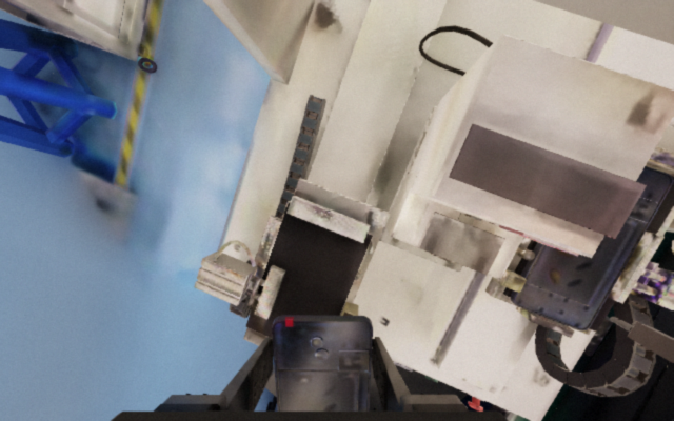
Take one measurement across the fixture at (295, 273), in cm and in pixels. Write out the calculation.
Actual span ≈ 19.4 cm
Endpoints: (250, 310), (376, 207)
Span in the image = √((376 − 250)² + (310 − 207)²) = 163 px
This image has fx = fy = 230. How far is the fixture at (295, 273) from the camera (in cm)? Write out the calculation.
Distance = focal length × actual span ÷ span in the image = 230 × 19.4 ÷ 163 = 27.4 cm
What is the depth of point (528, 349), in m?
0.340
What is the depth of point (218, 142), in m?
1.134
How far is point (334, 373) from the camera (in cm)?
18.2
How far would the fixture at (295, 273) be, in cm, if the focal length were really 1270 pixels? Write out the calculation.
Distance = focal length × actual span ÷ span in the image = 1270 × 19.4 ÷ 163 = 151.2 cm
